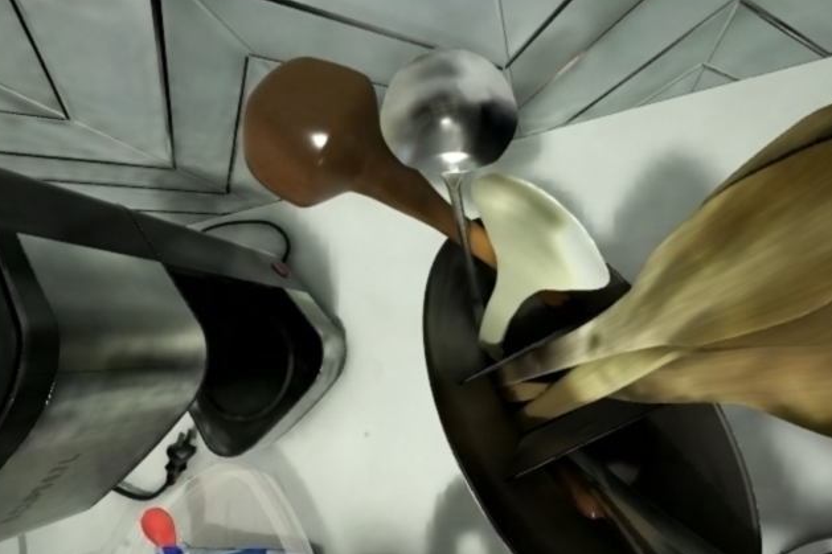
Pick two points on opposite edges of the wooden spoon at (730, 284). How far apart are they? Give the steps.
Physical size ≈ 3.8 cm
Endpoints: (694, 213), (754, 331)
Size in the image = √((754 − 694)² + (331 − 213)²) = 132 px
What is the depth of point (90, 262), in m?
0.206
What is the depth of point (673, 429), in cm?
23.4
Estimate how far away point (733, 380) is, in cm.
15.0
